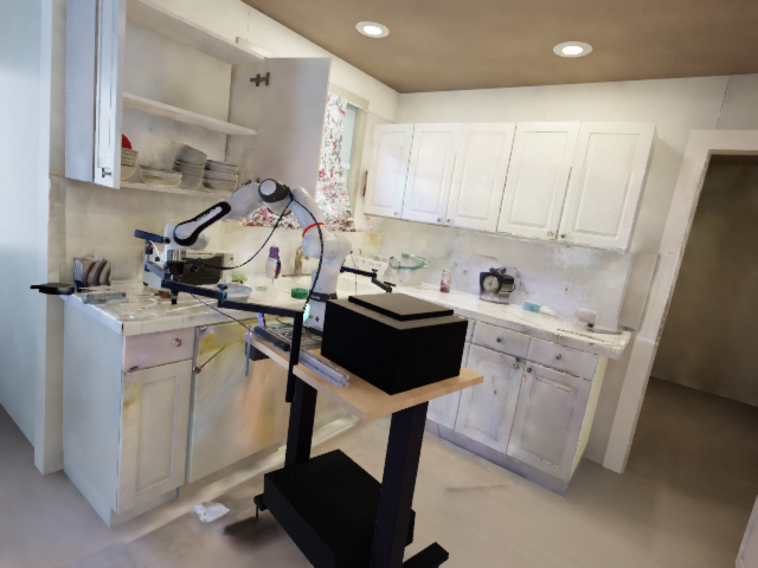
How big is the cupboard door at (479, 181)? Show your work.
True size: about 69.9 cm
Edges: (472, 228), (489, 123)
Apparent size = sqrt((489 - 472)^2 + (228 - 123)^2) = 106 px
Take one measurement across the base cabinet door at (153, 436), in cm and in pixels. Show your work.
True size: about 28.5 cm
Edges: (119, 435), (186, 437)
Apparent size = sqrt((186 - 119)^2 + (437 - 435)^2) = 67 px
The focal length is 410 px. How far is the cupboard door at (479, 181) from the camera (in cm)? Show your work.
Depth = focal length * true size / apparent size = 410 * 69.9 / 106 = 270.4 cm
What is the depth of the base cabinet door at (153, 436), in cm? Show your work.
Depth = focal length * true size / apparent size = 410 * 28.5 / 67 = 174.4 cm
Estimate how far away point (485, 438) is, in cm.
257.3
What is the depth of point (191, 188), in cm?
207.8
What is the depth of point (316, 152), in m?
2.023
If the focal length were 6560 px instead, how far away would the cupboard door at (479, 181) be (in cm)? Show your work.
Depth = focal length * true size / apparent size = 6560 * 69.9 / 106 = 4325.9 cm
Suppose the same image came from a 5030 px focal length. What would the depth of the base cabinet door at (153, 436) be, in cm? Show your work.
Depth = focal length * true size / apparent size = 5030 * 28.5 / 67 = 2139.6 cm
